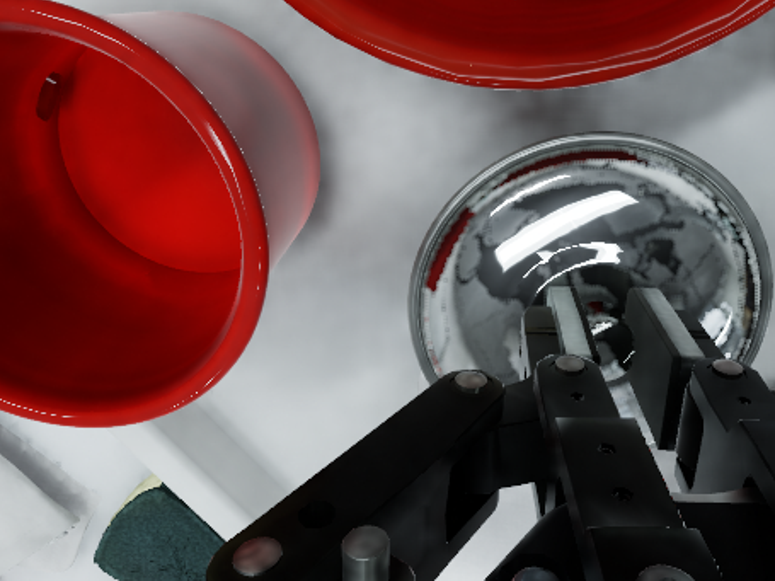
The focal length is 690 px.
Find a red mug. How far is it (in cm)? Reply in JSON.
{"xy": [57, 179], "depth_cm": 20.6}
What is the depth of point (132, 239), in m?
0.220
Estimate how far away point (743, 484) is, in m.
0.100
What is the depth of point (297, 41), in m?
0.196
